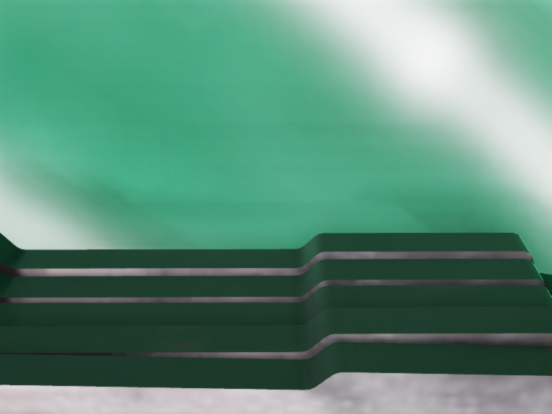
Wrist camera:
Q: Guess how far the point at column 38, row 348 is from the lens. In inches, please. Digits only.
A: 2.4
Q: Guess how far the point at column 301, row 305 is from the lens. In inches, please. Digits only.
A: 2.6
Q: Guess how far the point at column 347, row 399 is from the lens. In inches, please. Digits only.
A: 2.2
Q: Guess how far the point at column 453, row 308 is from the lens. In inches, please. Digits only.
A: 2.4
